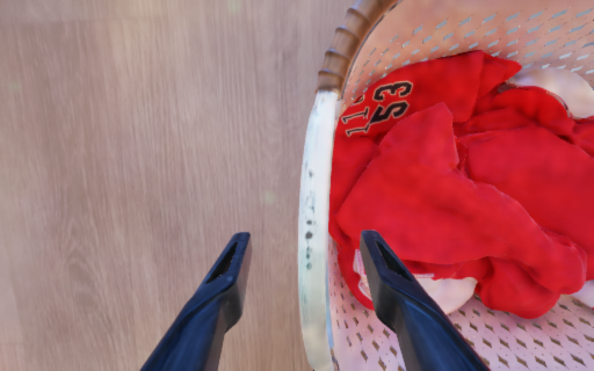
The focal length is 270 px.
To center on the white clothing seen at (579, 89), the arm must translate right.
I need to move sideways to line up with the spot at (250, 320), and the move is 5.3 centimetres to the left.
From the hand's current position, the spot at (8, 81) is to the left.
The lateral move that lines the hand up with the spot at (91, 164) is 20.1 centimetres to the left.
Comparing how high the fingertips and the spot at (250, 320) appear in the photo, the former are higher.
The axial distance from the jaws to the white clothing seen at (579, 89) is 12.5 centimetres.
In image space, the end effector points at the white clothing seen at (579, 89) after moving up.
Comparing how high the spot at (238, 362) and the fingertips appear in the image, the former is lower.
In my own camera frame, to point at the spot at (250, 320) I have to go down.
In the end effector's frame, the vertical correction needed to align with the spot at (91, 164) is 4.5 centimetres down.
